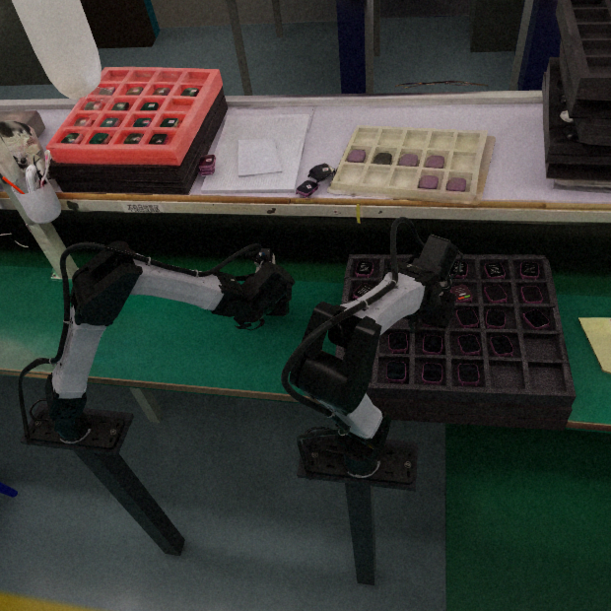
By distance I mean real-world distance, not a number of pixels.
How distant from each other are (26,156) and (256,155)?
21.22 inches

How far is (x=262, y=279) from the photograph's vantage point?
1.111 m

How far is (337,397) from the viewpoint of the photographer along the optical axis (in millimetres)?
730

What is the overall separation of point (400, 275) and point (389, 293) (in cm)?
7.1

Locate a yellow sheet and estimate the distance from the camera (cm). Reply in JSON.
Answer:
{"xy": [601, 329], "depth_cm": 121.4}

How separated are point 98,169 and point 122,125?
115 millimetres

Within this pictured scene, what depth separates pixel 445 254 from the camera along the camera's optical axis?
3.172 ft

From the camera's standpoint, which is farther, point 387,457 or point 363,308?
point 387,457

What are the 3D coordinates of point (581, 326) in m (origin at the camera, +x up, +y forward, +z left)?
(-0.046, 1.227, -0.598)

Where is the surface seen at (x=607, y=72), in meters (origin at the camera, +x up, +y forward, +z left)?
(0.405, 1.004, -0.526)

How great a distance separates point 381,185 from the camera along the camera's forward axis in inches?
47.18

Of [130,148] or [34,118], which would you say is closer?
[130,148]

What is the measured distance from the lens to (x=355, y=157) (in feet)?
4.199

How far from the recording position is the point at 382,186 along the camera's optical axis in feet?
3.923

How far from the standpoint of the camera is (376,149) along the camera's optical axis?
130.3 cm

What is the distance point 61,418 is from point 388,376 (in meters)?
0.636

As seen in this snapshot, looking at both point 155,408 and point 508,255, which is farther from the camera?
point 155,408

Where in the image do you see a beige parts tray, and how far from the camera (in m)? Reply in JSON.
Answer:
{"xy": [472, 145], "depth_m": 1.278}

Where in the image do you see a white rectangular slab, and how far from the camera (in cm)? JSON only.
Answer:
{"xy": [255, 150], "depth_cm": 134.1}

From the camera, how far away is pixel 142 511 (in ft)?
4.801
